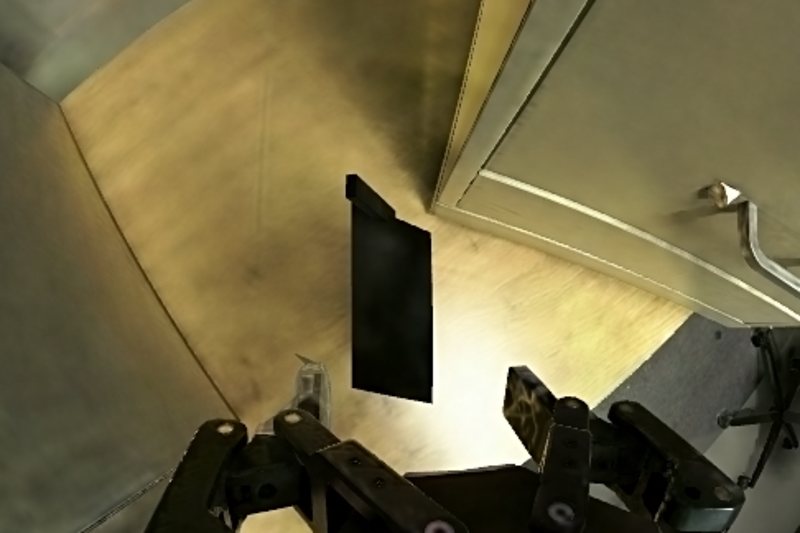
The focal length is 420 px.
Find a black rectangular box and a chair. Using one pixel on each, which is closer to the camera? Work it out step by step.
Black rectangular box: at (395, 285), depth ~ 22.2 cm
Chair: at (777, 415), depth ~ 100.0 cm
Comparison: 22.2 < 100.0
Closer to the camera: black rectangular box
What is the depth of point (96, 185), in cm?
38.8
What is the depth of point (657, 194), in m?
0.180
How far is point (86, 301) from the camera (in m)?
0.254
